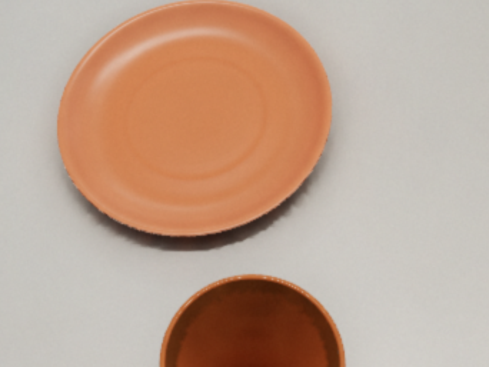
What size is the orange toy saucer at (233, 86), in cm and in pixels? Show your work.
True span ≈ 9.8 cm
Edges: (57, 117), (331, 117)
Span in pixels = 331 - 57 = 274 px
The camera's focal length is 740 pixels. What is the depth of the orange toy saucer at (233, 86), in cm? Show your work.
Distance = focal length · true span / span in pixels = 740 · 9.8 / 274 = 26.5 cm
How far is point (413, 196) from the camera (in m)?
0.250
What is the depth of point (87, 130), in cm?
26.7
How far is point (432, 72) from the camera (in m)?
0.274
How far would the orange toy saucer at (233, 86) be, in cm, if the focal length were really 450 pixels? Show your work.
Distance = focal length · true span / span in pixels = 450 · 9.8 / 274 = 16.1 cm
